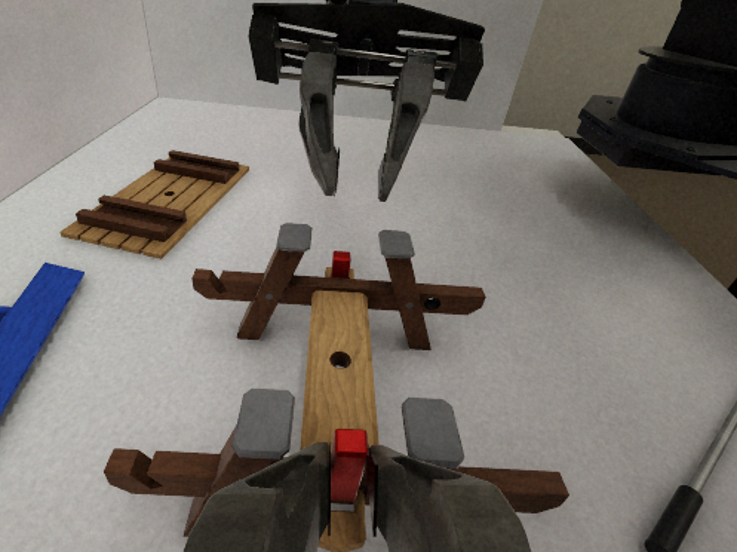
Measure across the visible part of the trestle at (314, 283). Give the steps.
True size ≈ 19.1 cm
Opposite edges: (192, 276), (484, 294)
Size in pixels = sqrt((484 - 192)^2 + (294 - 276)^2) = 293 px
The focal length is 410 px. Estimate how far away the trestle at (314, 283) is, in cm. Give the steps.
Distance from the camera = focal length * true size / size in pixels = 410 * 19.1 / 293 = 26.7 cm
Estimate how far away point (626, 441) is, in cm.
25.2
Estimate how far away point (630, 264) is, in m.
0.408
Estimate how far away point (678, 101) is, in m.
0.395
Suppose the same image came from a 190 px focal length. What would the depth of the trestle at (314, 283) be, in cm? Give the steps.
Distance from the camera = focal length * true size / size in pixels = 190 * 19.1 / 293 = 12.4 cm
